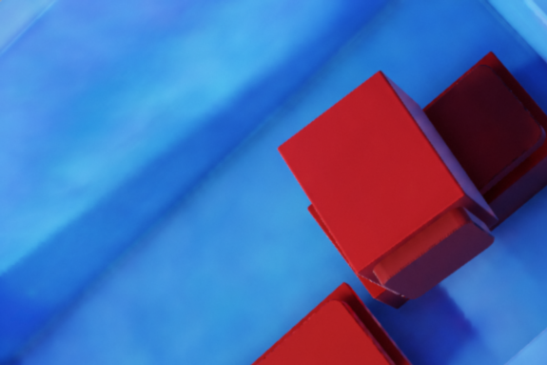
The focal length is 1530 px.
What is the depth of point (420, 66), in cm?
42.7
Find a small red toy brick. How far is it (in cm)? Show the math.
Pixel: (377, 220)
Edges: (331, 107), (447, 276)
Span in the image = √((447 - 331)² + (276 - 107)²) = 205 px
Real span ≈ 5.1 cm
Distance from the camera = focal length × real span / span in the image = 1530 × 5.1 / 205 = 38.1 cm
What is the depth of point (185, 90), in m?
0.40
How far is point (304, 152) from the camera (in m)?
0.37
